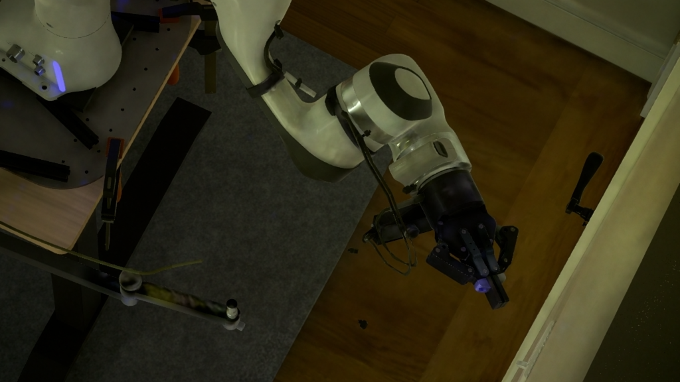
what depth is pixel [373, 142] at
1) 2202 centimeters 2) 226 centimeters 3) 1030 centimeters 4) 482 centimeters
2
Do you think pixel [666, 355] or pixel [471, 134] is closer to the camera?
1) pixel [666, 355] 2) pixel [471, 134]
1
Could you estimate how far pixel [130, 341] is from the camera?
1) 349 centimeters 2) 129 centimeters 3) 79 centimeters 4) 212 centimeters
1
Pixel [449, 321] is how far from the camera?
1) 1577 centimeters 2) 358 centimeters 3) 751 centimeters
2
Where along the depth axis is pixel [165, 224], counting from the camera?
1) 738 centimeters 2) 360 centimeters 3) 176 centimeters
2
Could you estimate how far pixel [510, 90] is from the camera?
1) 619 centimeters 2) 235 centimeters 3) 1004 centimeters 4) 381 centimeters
4
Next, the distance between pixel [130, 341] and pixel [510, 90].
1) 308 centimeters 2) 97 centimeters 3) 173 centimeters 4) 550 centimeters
2
